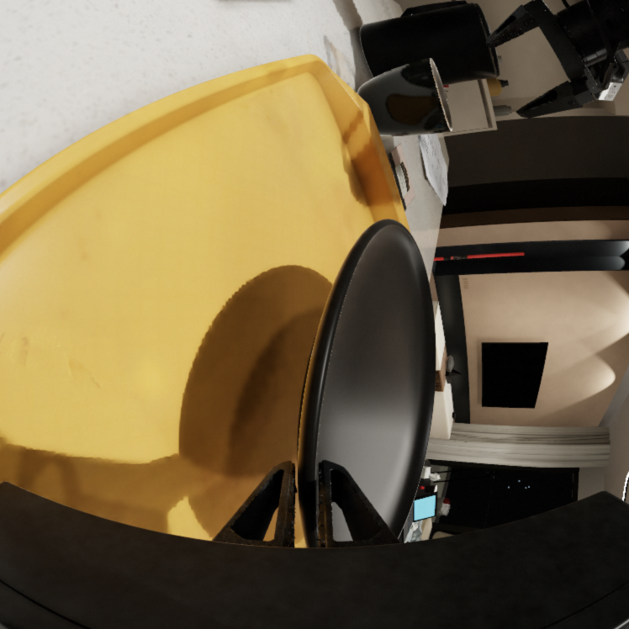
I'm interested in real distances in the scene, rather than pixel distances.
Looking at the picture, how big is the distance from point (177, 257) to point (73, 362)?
6.6cm

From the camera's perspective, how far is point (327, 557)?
0.101 ft

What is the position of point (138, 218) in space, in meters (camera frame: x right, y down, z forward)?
(-0.074, -0.040, 0.121)

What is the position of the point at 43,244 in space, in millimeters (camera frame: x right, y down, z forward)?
(-95, -24, 87)

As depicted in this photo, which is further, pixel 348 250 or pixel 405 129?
pixel 405 129

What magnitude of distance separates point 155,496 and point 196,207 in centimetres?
13.8

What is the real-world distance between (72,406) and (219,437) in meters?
0.080

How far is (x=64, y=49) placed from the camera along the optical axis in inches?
3.06

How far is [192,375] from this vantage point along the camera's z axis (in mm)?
147

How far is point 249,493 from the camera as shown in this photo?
0.175 meters

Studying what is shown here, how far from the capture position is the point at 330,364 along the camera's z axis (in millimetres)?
117

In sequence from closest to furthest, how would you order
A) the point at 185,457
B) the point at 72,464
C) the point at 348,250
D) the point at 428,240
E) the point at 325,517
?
the point at 325,517 < the point at 72,464 < the point at 185,457 < the point at 348,250 < the point at 428,240

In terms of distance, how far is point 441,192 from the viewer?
2.504 ft

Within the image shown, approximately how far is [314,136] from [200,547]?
0.272 m

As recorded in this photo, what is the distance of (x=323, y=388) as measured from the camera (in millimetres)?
91

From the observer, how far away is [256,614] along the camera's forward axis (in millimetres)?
21

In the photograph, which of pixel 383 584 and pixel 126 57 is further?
pixel 126 57
